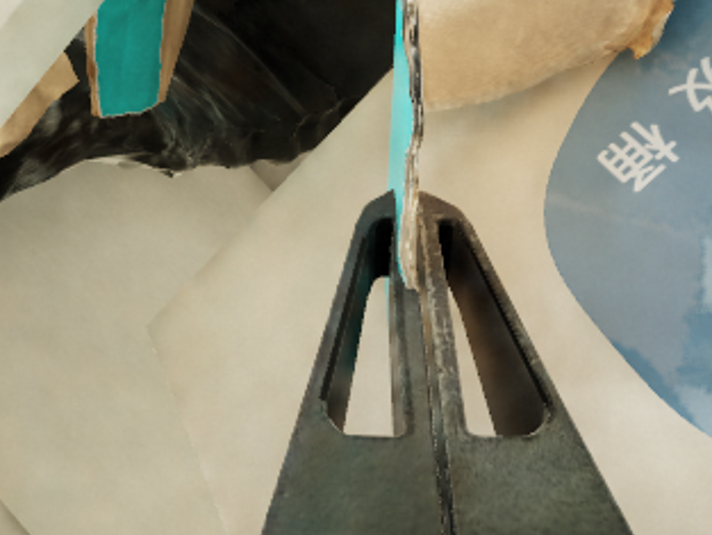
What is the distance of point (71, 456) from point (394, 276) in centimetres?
17.4

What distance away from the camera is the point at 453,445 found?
7.7 centimetres

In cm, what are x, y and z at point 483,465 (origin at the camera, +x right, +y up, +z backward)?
(1.3, -2.0, -7.4)

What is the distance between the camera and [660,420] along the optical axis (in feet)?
0.46

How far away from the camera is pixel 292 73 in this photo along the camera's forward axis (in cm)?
48.0

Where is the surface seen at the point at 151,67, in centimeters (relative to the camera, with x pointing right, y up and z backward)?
(-6.7, 6.6, -25.2)

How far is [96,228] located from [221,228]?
0.13m

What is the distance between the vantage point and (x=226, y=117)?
0.41 meters

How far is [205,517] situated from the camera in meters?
0.26

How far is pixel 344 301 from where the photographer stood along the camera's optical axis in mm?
97

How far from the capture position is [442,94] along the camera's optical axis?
170mm

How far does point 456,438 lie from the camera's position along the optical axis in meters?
0.08

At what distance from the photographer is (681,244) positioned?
0.483 ft

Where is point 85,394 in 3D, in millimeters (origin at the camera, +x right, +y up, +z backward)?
(-94, -44, -263)
